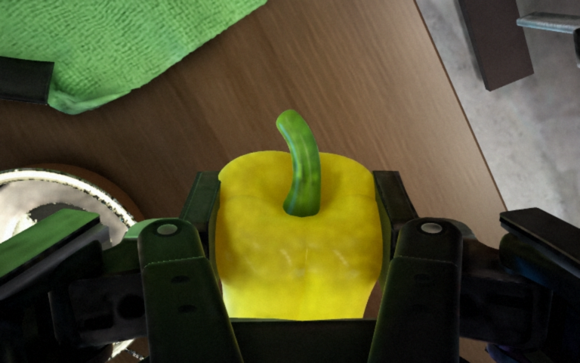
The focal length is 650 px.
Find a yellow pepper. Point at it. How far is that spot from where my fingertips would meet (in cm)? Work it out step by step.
Where the fingertips would meet: pixel (296, 202), depth ≈ 18.0 cm
Yellow pepper: pixel (285, 261), depth ≈ 14.6 cm
Forward = object depth - fingertip depth = 14.6 - 18.0 = -3.4 cm
Right of the fingertips ≈ -0.3 cm
Down from the fingertips ≈ 1.2 cm
Total distance = √(forward² + right² + down²) = √((-3.4)² + (-0.3)² + 1.2²) = 3.6 cm
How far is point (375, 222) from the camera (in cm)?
15.4
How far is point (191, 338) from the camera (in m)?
0.089
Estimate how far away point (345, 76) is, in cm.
29.3
